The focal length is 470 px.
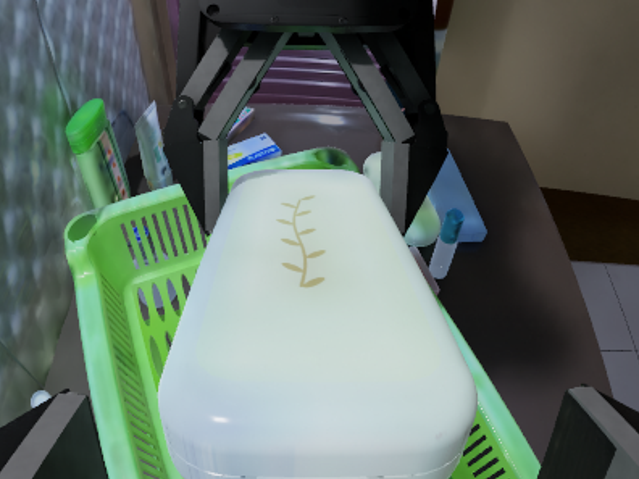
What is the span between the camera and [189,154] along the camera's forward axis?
17.9 cm

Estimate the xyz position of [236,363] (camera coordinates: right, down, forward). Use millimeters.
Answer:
(-16, 24, 87)

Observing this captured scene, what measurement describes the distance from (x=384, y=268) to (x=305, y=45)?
0.121m

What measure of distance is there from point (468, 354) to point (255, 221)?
14.8 centimetres

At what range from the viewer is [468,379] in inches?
3.41

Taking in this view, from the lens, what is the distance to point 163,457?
0.231 meters

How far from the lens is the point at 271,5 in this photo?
15.5cm

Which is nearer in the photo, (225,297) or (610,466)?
(610,466)

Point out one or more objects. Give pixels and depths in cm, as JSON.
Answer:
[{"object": "green lotion bottle", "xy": [115, 189], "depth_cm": 52.3}, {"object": "cream tube", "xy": [154, 145], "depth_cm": 54.7}, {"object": "rounded rectangular case", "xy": [333, 354], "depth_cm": 9.1}]

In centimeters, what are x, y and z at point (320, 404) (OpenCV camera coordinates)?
(0.0, 2.8, 7.8)

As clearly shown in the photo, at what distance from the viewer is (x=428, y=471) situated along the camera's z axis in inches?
3.12

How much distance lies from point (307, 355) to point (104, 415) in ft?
0.547

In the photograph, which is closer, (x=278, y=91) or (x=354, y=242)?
(x=354, y=242)

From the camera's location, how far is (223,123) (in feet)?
0.581

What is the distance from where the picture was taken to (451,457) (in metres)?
0.080

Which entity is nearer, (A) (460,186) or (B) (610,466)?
(B) (610,466)

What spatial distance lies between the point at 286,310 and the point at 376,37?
0.124 metres

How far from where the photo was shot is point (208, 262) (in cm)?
12.8
